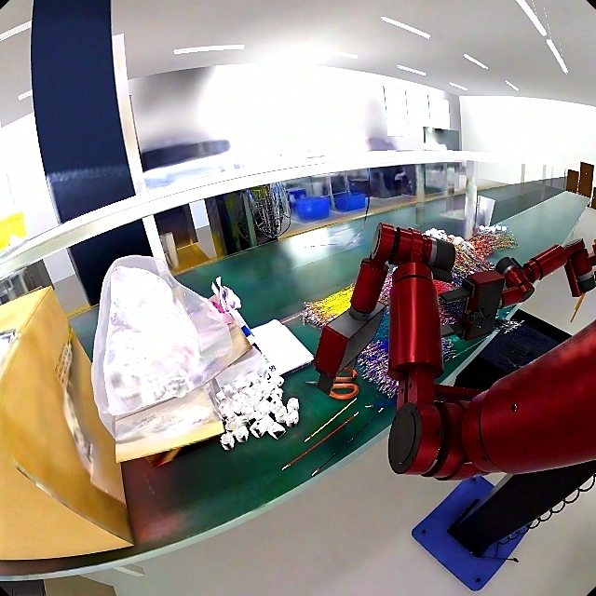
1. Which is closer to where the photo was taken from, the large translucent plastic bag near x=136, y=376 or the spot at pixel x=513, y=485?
large translucent plastic bag near x=136, y=376
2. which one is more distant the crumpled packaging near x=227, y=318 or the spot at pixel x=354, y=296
crumpled packaging near x=227, y=318
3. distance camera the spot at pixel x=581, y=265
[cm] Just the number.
51.6
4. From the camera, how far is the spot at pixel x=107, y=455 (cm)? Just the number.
42.6
